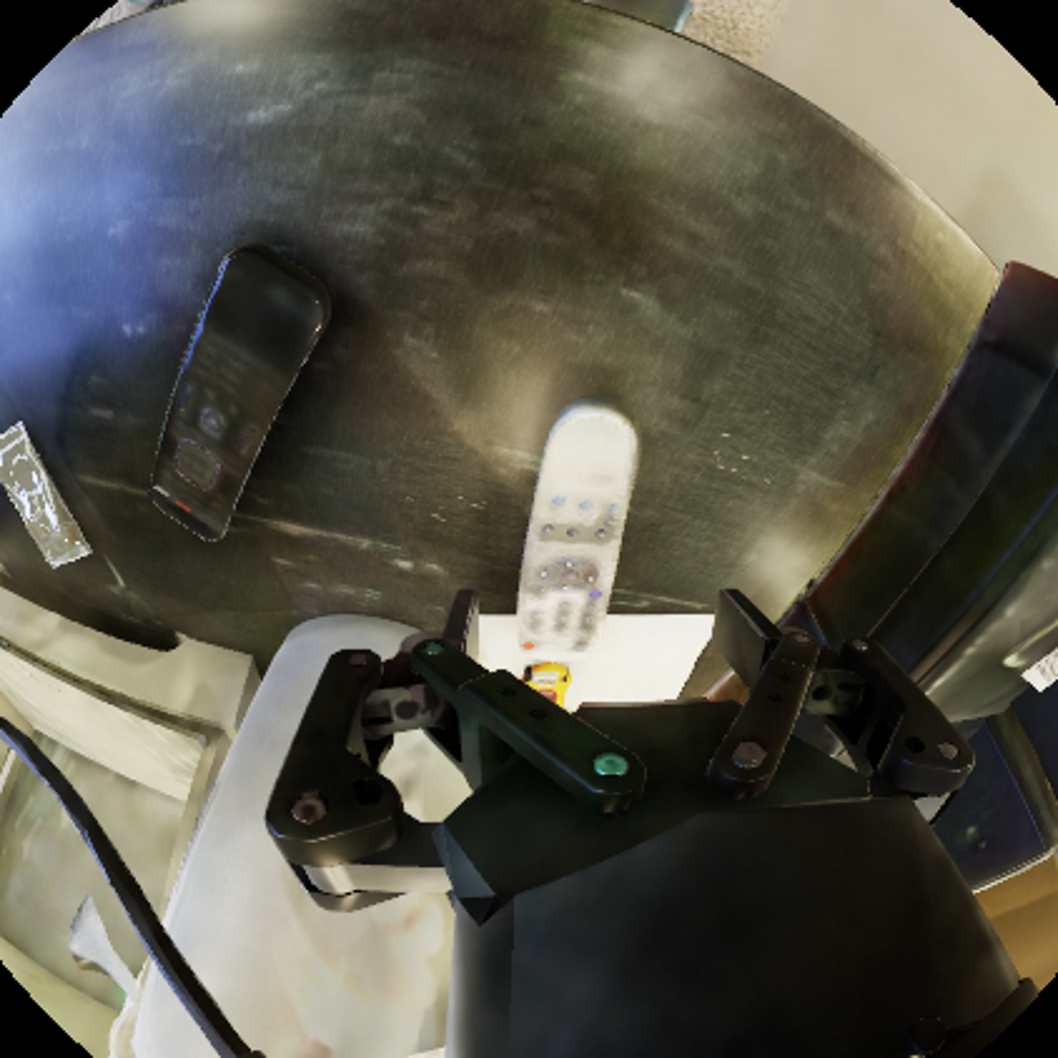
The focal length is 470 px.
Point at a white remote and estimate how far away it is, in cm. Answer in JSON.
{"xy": [572, 570], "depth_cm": 22.3}
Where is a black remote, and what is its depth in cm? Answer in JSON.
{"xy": [206, 445], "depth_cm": 17.4}
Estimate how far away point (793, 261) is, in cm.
14.6
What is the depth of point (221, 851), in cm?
14.9
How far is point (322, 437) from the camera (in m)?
0.200
